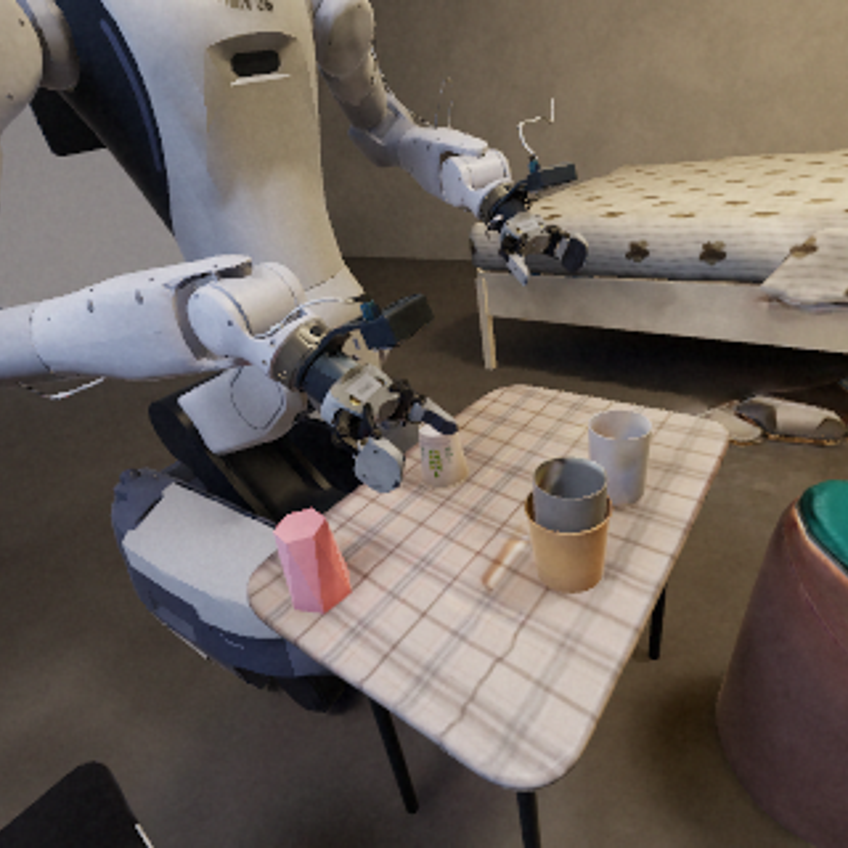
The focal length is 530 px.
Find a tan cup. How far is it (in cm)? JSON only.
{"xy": [576, 565], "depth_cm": 52.7}
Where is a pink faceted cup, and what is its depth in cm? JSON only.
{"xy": [314, 555], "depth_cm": 54.3}
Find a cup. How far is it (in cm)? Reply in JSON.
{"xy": [557, 491], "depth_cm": 57.2}
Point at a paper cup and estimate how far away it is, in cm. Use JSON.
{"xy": [451, 473], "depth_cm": 73.0}
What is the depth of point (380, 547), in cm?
65.1
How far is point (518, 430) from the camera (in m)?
0.850
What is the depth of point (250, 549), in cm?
88.3
